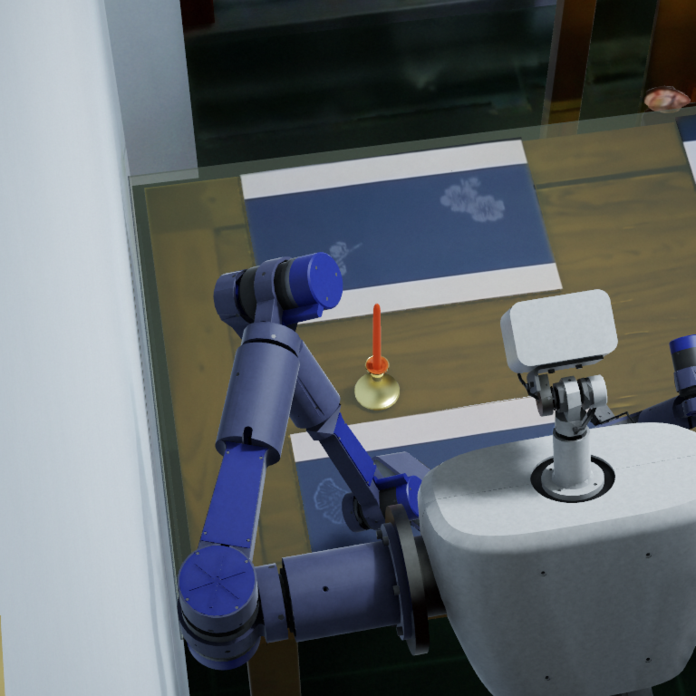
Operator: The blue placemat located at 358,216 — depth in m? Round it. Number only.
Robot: 3.3
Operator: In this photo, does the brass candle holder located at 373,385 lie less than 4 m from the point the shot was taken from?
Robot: yes
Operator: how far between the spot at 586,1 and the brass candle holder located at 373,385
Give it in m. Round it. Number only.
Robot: 0.8
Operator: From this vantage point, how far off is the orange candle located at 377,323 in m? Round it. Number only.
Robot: 2.9
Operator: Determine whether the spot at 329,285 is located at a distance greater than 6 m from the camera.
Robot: no
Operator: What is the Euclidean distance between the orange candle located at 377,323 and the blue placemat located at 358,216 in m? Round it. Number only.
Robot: 0.4
